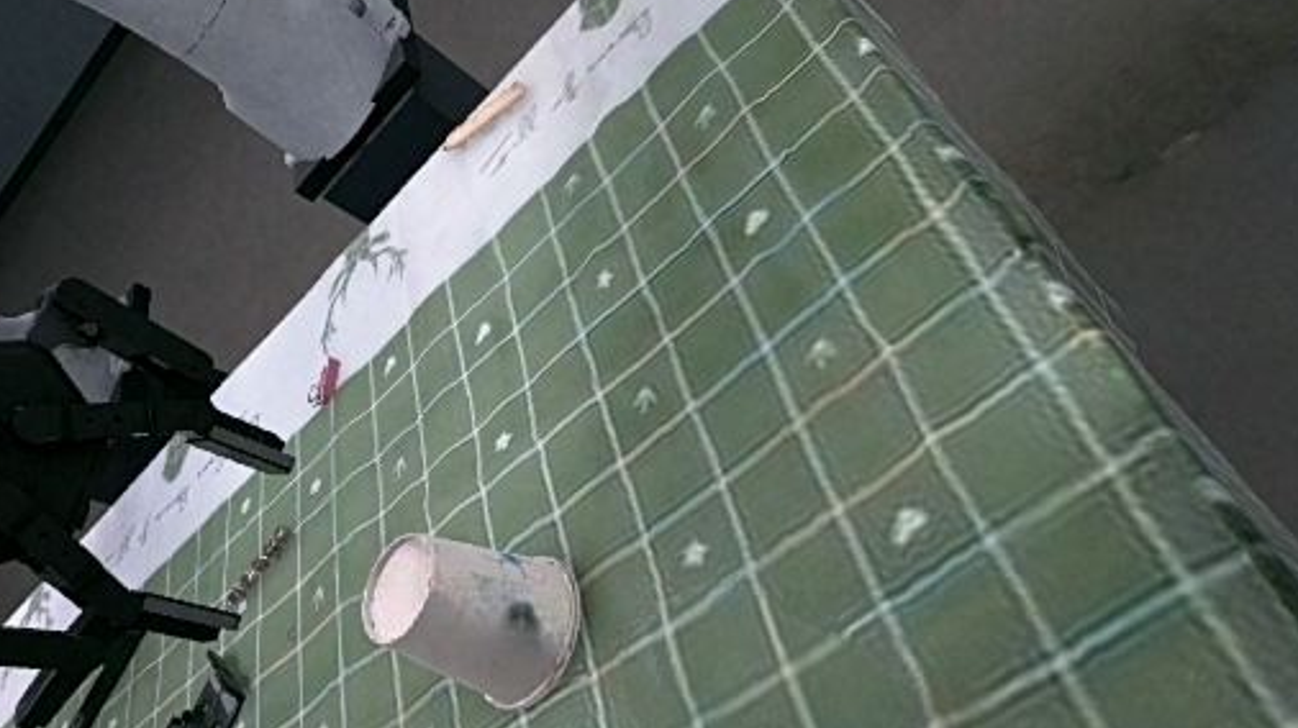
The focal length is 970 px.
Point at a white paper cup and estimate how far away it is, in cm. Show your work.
Position in the image: (424, 595)
Edges: (380, 556), (564, 654)
Apparent size = √((564 − 380)² + (654 − 556)²) = 208 px
Physical size ≈ 10.0 cm
Depth = focal length × physical size ÷ apparent size = 970 × 10.0 ÷ 208 = 46.6 cm
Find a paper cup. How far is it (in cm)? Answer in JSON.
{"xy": [455, 557], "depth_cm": 44.8}
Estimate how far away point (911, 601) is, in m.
0.37
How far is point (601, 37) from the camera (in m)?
0.68
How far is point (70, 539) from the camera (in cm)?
33.6
